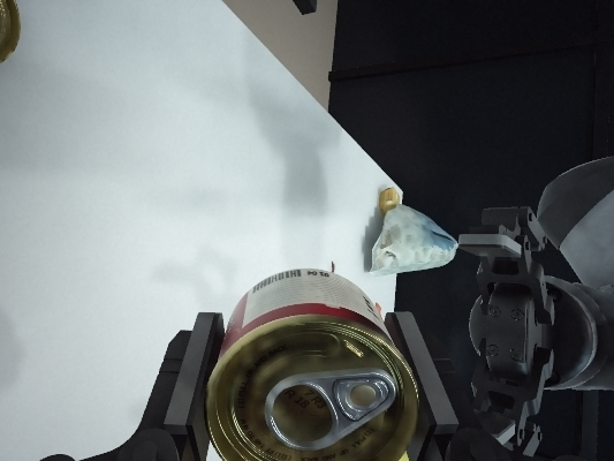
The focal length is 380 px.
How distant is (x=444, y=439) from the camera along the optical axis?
0.090m

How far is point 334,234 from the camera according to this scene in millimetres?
668

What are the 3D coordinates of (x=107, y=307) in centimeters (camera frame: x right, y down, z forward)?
(-13.9, 5.4, 26.0)

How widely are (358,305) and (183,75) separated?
286 millimetres

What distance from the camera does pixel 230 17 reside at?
14.61 inches

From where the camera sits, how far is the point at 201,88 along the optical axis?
33.7 cm

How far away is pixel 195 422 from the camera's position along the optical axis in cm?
8.7

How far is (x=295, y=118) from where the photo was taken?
20.04 inches

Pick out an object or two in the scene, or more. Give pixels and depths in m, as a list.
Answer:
- bag (410, 236): 0.853 m

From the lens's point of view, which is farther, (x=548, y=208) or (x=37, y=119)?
(x=548, y=208)

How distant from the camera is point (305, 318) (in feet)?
0.286

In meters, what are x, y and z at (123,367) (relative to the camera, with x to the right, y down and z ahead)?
(-0.135, 0.101, 0.275)

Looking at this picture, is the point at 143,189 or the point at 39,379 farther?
the point at 143,189

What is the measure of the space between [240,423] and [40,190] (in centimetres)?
19.5

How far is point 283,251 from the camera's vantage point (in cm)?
49.9

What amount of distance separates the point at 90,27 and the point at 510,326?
32.0 centimetres

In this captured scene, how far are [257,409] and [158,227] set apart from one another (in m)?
0.233

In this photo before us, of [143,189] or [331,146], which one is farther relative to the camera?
[331,146]
